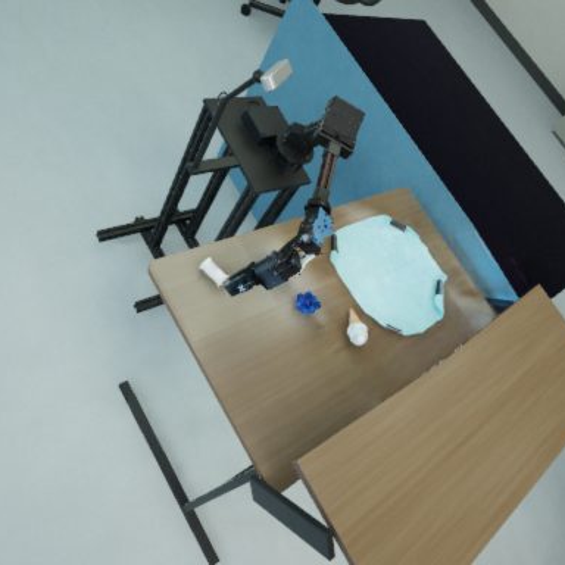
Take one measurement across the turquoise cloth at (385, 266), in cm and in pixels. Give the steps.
Physical size ~ 31.0 cm
Opposite edges: (355, 223), (429, 327)
Size in the image = sqrt((429 - 355)**2 + (327 - 223)**2) = 128 px
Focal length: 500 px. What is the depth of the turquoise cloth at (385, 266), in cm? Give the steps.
Depth = focal length * physical size / size in the image = 500 * 31.0 / 128 = 121.1 cm
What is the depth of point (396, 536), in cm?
76.2
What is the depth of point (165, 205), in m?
1.591
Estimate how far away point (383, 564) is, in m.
0.731
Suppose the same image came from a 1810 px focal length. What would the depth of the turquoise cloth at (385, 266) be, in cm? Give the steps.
Depth = focal length * physical size / size in the image = 1810 * 31.0 / 128 = 438.4 cm
